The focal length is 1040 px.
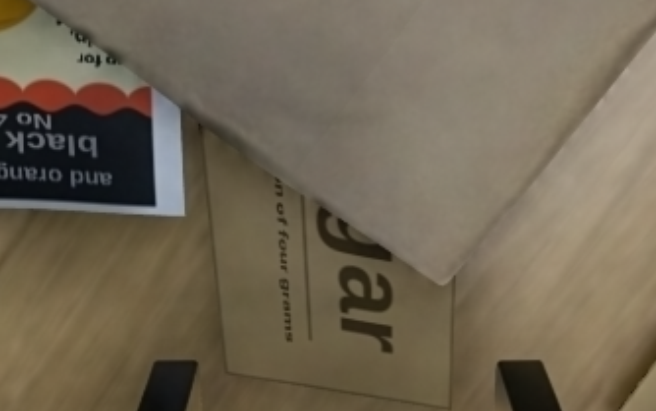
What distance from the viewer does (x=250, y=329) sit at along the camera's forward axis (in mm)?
196

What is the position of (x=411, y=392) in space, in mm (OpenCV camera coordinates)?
(16, 36, 200)

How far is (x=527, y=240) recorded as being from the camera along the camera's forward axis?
7.58 inches

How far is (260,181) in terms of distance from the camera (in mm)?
187

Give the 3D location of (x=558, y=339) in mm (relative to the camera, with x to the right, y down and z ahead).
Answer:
(44, 25, 199)

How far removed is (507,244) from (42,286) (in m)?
0.09

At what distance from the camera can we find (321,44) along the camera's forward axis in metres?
0.17

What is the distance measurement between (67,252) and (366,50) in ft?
0.22

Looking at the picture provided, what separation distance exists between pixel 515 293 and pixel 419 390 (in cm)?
2.6

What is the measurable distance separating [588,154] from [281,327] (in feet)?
0.21

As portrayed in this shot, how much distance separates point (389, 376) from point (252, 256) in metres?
0.04

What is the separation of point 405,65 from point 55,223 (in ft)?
0.23

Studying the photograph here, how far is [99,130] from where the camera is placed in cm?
18.4

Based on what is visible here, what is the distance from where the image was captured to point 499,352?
200 millimetres

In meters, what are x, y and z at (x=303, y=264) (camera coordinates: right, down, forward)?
(-0.004, 0.011, 0.192)

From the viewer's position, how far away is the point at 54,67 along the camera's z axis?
0.589 ft

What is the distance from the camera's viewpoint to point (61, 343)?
200 millimetres

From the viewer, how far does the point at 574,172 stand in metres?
0.19
